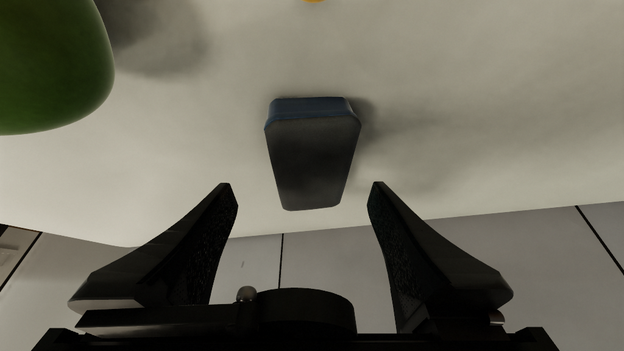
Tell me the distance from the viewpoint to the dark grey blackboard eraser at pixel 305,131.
~11.1 centimeters
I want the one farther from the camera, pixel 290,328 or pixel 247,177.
Pixel 247,177
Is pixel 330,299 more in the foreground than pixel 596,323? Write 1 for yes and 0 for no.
1
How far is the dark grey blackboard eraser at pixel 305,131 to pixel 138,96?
~10.3 centimeters
